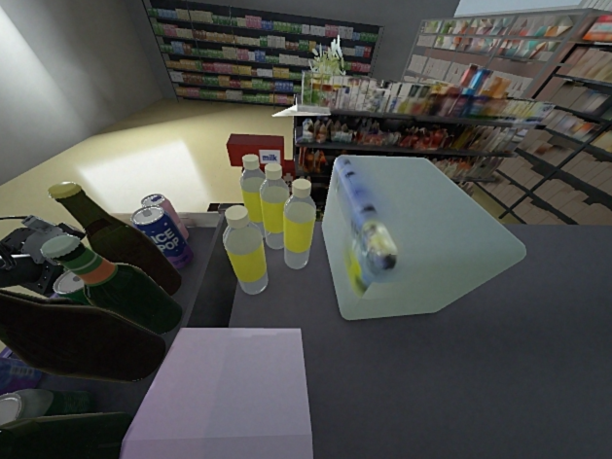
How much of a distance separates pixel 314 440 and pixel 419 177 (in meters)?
0.517

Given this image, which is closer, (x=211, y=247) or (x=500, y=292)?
(x=211, y=247)

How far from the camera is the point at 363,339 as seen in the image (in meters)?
0.405

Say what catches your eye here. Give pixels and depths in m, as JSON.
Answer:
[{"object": "green bottle", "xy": [99, 281], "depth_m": 0.247}, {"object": "pale green pack", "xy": [388, 253], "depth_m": 0.249}, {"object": "brown bottle", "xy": [120, 345], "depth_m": 0.257}, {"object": "water bottle", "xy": [250, 273], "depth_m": 0.371}]

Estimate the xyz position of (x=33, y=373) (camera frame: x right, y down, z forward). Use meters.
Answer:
(-0.457, 0.243, 0.309)

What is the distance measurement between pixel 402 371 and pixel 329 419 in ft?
0.552

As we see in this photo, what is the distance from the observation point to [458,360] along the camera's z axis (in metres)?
0.393

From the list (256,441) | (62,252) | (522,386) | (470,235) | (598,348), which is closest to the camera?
(256,441)

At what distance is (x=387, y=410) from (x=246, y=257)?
375 mm

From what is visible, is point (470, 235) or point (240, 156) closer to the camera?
point (470, 235)

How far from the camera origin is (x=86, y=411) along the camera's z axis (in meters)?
0.285

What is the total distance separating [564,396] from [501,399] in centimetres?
13.8

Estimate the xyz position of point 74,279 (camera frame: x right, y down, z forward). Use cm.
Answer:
(-41.4, 9.0, 33.0)

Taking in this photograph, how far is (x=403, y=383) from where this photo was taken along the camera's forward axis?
358 mm

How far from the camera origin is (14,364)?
291mm

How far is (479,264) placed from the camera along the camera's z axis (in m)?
0.276

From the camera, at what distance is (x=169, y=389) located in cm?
14.1

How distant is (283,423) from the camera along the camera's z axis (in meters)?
0.129
